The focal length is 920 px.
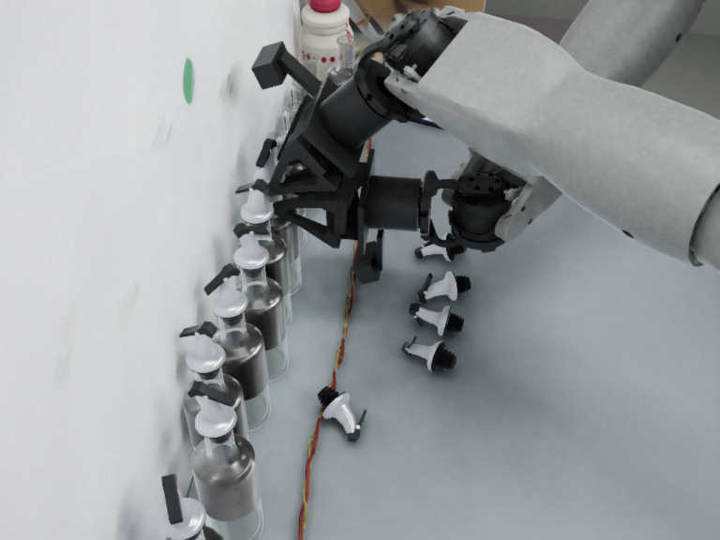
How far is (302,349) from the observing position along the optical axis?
39.53 inches

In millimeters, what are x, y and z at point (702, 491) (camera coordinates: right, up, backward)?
(323, -209, -865)

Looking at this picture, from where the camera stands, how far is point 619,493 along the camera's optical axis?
0.865 metres

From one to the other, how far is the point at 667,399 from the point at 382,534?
334mm

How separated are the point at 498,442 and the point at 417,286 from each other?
234mm

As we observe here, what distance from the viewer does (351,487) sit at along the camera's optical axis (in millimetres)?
873

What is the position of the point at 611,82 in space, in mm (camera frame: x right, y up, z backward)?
(194, 145, -709)

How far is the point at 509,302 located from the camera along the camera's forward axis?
1.054 meters

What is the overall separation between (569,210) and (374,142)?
0.957 feet

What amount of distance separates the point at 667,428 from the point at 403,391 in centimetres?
26.7

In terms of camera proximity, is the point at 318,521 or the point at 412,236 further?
the point at 412,236

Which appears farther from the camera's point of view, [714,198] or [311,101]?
[311,101]

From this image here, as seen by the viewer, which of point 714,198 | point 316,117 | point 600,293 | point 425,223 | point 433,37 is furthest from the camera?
point 600,293

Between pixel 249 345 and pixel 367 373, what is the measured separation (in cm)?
16.8

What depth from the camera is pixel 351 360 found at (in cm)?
99.1

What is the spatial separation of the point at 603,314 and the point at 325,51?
0.522 metres

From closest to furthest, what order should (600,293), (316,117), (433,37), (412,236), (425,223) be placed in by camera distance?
(433,37), (316,117), (425,223), (600,293), (412,236)

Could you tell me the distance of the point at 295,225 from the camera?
1007mm

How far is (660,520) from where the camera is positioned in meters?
0.843

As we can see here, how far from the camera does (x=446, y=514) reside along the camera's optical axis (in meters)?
0.851

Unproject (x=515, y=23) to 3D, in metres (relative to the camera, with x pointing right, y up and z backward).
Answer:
(0.128, 0.203, -0.756)

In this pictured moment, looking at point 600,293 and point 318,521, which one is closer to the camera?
point 318,521

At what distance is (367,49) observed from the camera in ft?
2.749
